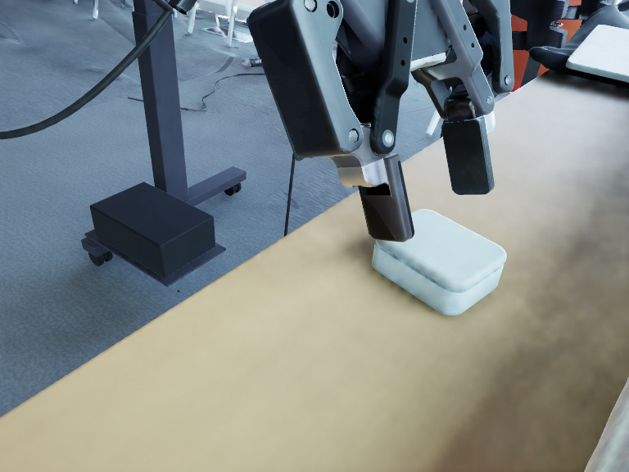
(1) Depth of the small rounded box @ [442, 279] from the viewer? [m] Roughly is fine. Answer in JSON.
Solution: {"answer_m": 0.23}
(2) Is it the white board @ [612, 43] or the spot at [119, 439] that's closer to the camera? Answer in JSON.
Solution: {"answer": "spot at [119, 439]"}
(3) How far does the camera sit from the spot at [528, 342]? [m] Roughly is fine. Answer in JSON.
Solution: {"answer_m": 0.23}
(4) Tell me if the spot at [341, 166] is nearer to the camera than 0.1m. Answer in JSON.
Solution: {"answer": false}
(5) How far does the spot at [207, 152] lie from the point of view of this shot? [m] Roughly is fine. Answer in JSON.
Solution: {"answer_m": 1.93}
